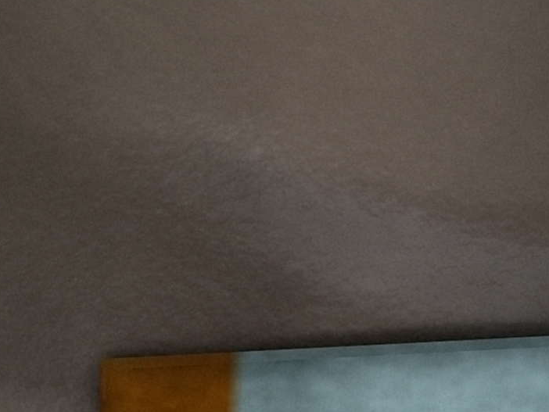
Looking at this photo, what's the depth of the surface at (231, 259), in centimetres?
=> 16.2 cm
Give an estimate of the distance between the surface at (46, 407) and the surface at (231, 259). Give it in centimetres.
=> 4.1 cm
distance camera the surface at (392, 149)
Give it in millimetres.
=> 159 mm
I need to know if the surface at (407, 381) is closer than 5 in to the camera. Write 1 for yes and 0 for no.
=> 0
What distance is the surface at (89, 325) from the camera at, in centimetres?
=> 16.2 cm
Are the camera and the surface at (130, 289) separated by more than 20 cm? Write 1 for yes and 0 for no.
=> 0
